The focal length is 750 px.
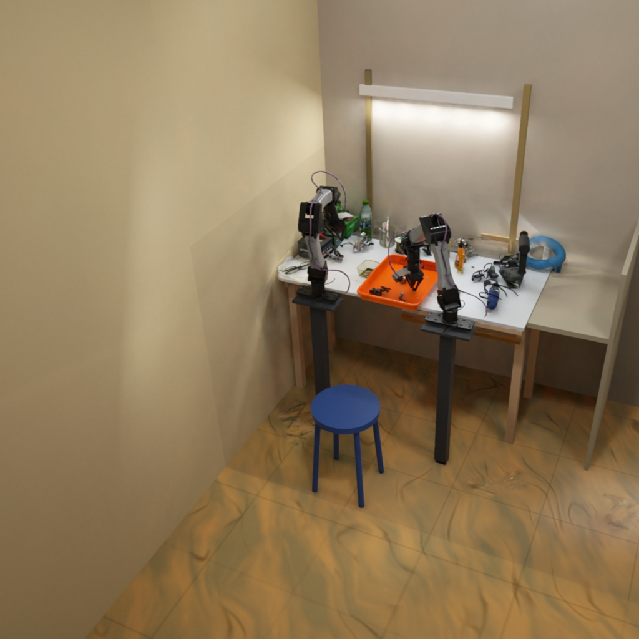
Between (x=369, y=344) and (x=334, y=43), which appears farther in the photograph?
(x=369, y=344)

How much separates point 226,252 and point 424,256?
3.472ft

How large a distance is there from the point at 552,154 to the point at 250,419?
6.234 ft

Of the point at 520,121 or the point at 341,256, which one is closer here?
the point at 520,121

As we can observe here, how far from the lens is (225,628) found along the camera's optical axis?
9.410 feet

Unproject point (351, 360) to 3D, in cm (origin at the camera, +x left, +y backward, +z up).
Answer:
(-18.0, -428.8, -23.4)

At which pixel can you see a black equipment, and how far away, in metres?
[510,276], 3.415 metres

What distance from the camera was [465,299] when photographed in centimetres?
337.8

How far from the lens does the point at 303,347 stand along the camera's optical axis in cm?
414.6

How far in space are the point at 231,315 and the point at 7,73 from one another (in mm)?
1557

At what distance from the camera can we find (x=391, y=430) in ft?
12.370

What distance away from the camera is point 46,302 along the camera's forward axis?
232.6 cm

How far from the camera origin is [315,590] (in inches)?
117.80

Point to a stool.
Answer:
[345,400]

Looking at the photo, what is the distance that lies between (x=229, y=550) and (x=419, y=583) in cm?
80.7

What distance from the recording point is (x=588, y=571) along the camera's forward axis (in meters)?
3.001

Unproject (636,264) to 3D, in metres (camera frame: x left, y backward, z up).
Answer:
(-1.460, -3.446, 0.251)

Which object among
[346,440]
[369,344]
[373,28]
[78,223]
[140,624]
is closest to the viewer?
[78,223]

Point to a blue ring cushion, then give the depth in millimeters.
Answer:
(538,242), 3558 millimeters

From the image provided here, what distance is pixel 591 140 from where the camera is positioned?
10.667 ft
